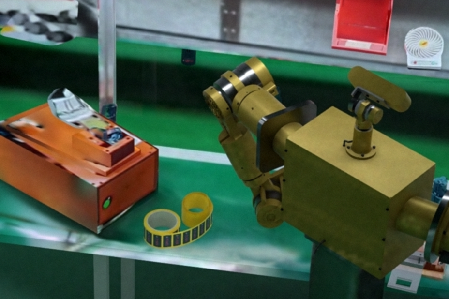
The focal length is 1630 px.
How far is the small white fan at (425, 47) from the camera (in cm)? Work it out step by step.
Actual span ≈ 10.3 cm
Opposite edges: (404, 47), (443, 48)
Apparent span = √((443 − 404)² + (48 − 47)²) = 39 px
Distance from the camera = focal length × actual span ÷ apparent span = 1630 × 10.3 ÷ 39 = 430.5 cm
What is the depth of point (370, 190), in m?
3.647
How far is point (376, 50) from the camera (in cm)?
435.5
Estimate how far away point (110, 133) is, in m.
4.276
